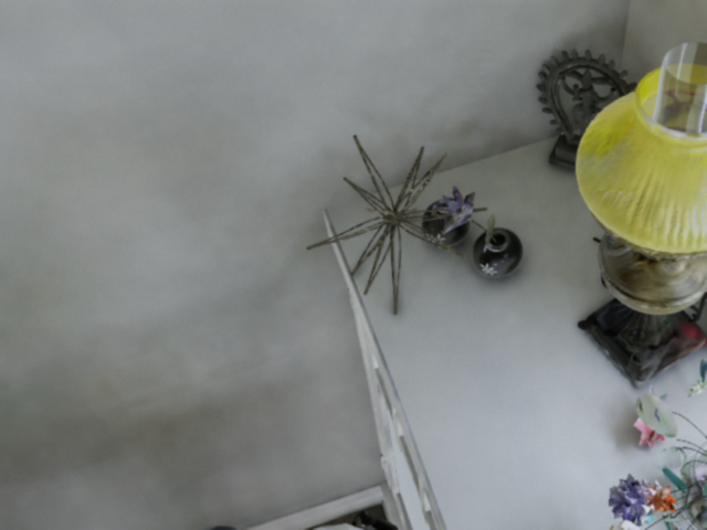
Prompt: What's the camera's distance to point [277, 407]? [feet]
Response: 6.7

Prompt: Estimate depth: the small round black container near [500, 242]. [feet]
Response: 4.9

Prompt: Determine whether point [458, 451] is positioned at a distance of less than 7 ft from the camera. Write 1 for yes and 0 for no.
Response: 1

